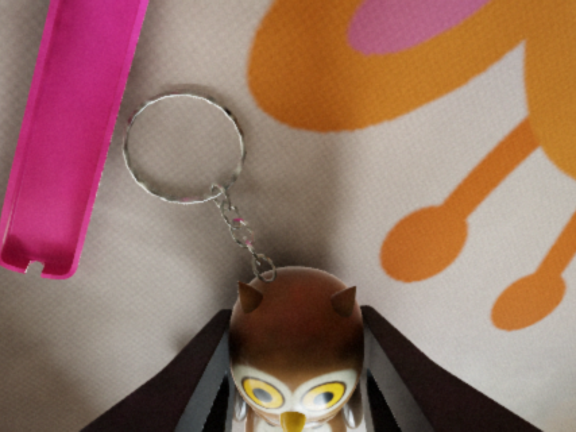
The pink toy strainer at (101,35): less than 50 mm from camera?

no

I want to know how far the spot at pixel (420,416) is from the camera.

approx. 66 mm

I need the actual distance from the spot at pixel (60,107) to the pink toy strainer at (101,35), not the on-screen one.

approx. 15 mm

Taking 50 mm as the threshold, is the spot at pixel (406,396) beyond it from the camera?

yes

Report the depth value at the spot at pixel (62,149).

approx. 90 mm

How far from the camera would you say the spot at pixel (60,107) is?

approx. 86 mm

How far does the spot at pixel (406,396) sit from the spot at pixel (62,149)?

approx. 76 mm

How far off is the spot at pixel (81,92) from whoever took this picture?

approx. 86 mm

